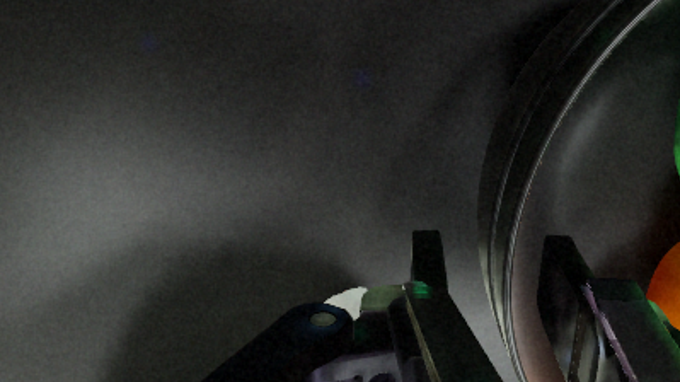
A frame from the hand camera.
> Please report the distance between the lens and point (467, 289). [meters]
0.250 m or so.
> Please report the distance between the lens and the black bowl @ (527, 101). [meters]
0.161 m or so.
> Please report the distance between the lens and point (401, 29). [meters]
0.213 m or so.
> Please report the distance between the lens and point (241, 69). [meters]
0.212 m or so.
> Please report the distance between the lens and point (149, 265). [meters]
0.232 m or so.
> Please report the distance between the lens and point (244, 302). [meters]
0.241 m or so.
